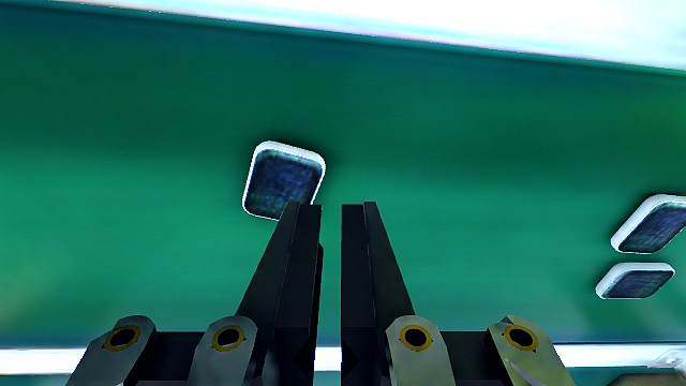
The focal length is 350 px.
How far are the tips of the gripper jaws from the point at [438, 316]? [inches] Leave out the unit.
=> 8.4
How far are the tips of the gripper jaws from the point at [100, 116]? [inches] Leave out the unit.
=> 5.1
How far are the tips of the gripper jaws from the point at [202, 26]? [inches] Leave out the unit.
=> 4.0
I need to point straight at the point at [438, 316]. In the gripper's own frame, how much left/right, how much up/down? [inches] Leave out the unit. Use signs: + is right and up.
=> 3.4, -6.3
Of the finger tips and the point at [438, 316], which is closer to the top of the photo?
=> the finger tips
